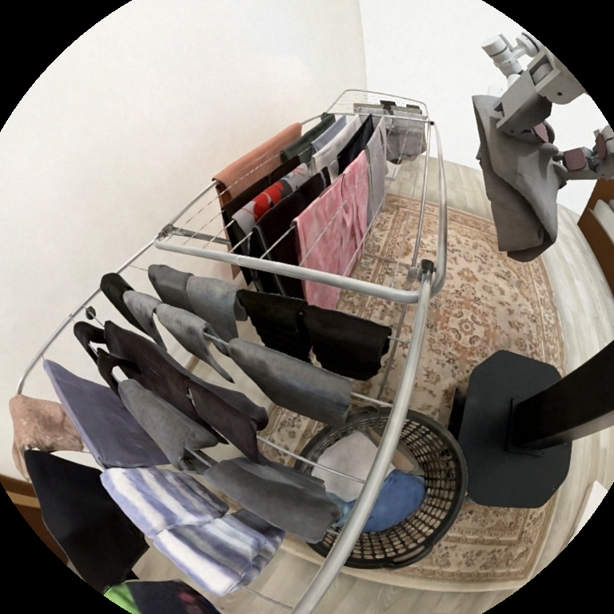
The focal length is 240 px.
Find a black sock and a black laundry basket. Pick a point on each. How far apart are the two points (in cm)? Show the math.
Black sock: pixel (332, 336), depth ≈ 23.2 cm
Black laundry basket: pixel (424, 552), depth ≈ 32.1 cm
Gap in the image plane ≈ 62.0 cm
Depth gap = 32.1 − 23.2 = 8.9 cm
Distance = √(gap in the image plane² + depth gap²) = √(62.0² + 8.9²) = 62.6 cm
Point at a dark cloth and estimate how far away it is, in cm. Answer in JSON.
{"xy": [112, 360], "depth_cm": 20.8}
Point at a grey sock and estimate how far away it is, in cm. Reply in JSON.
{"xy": [282, 501], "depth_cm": 11.7}
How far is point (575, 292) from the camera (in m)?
1.001
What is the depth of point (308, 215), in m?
0.409
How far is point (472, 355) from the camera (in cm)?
91.8
